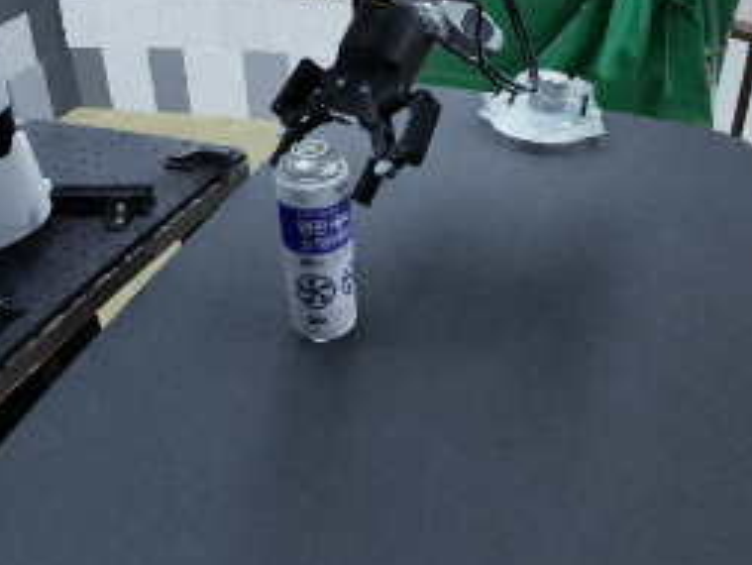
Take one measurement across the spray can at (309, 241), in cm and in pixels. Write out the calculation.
Physical span ≈ 5.7 cm
Edges: (282, 244), (350, 237)
Span in the image = √((350 − 282)² + (244 − 237)²) = 68 px
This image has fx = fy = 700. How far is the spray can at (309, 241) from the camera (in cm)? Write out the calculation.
Distance = focal length × physical span / span in the image = 700 × 5.7 / 68 = 58.7 cm
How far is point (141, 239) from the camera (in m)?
0.760
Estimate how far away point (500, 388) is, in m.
0.586
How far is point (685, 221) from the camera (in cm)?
79.1
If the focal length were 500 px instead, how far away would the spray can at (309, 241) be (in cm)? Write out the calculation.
Distance = focal length × physical span / span in the image = 500 × 5.7 / 68 = 41.9 cm
